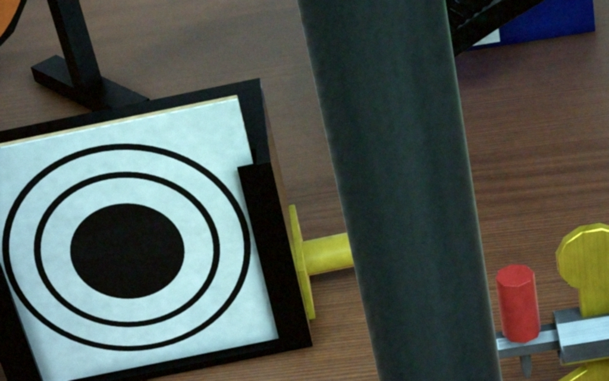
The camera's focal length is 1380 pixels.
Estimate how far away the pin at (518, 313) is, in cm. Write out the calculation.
Physical size ≈ 2.7 cm
Edges: (513, 264), (522, 342)
Apparent size = sqrt((522 - 513)^2 + (342 - 264)^2) = 79 px
Depth = focal length * physical size / apparent size = 1380 * 2.7 / 79 = 47.2 cm
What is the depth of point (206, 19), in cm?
93.5
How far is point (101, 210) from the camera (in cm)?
57.0
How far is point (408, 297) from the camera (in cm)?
23.6
